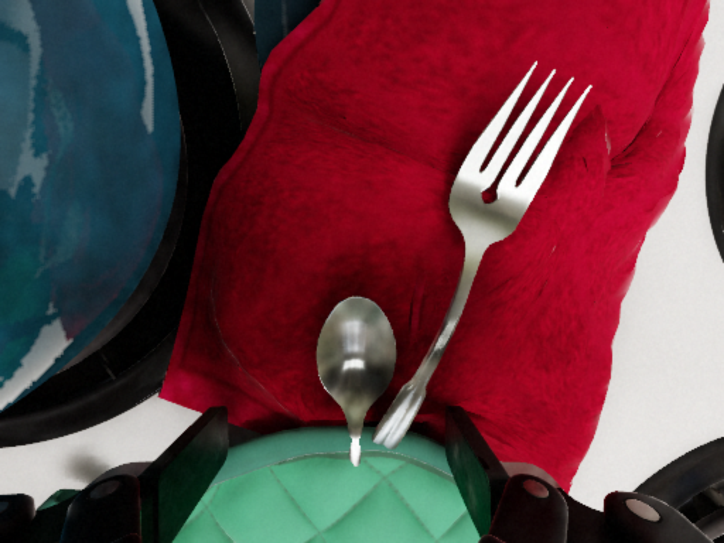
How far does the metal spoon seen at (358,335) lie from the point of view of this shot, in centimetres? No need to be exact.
11 centimetres
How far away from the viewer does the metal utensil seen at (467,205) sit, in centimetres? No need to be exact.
9 centimetres
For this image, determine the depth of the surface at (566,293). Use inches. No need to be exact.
4 inches
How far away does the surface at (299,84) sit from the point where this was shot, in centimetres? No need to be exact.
9 centimetres
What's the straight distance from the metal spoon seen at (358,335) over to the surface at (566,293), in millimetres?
79 millimetres
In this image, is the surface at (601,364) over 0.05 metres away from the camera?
yes
